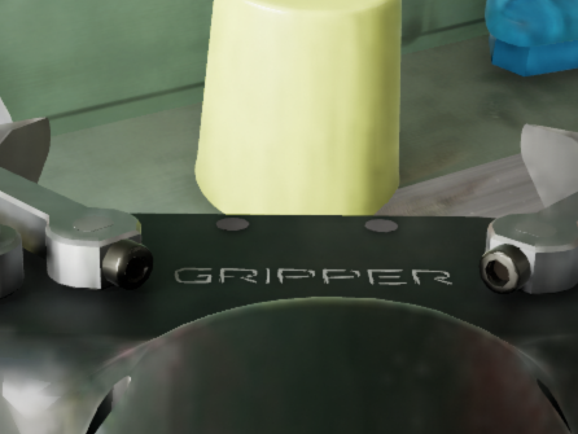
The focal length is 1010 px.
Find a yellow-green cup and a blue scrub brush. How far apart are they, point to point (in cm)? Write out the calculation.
Yellow-green cup: at (318, 149), depth ≈ 35.6 cm
Blue scrub brush: at (569, 11), depth ≈ 46.4 cm
Gap across the image ≈ 13.4 cm
Depth gap = 46.4 - 35.6 = 10.8 cm
Total distance = √(gap across the image² + depth gap²) = √(13.4² + 10.8²) = 17.2 cm
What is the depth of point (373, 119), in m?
0.361
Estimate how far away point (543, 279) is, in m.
0.116
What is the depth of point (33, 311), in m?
0.111
